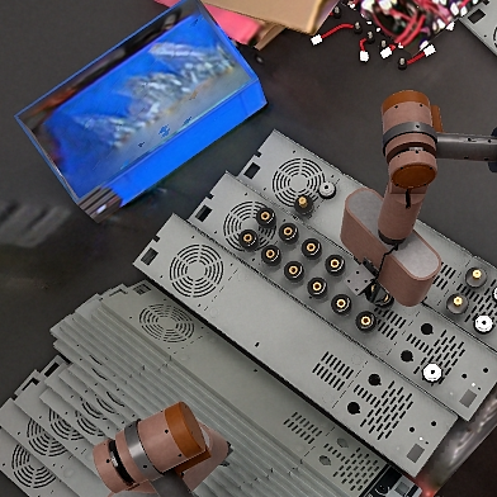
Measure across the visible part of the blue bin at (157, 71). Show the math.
Actual size ~ 36.1 cm
Opposite edges: (53, 171), (233, 44)
Size in the image = sqrt((233 - 53)**2 + (171 - 44)**2) = 220 px
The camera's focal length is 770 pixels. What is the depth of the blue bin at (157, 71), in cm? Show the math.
Distance = focal length * actual size / size in the image = 770 * 36.1 / 220 = 126.3 cm
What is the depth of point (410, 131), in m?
0.811
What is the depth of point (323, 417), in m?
1.139
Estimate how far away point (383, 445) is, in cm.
107.8
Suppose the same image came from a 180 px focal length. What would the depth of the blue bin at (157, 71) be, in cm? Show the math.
Distance = focal length * actual size / size in the image = 180 * 36.1 / 220 = 29.5 cm
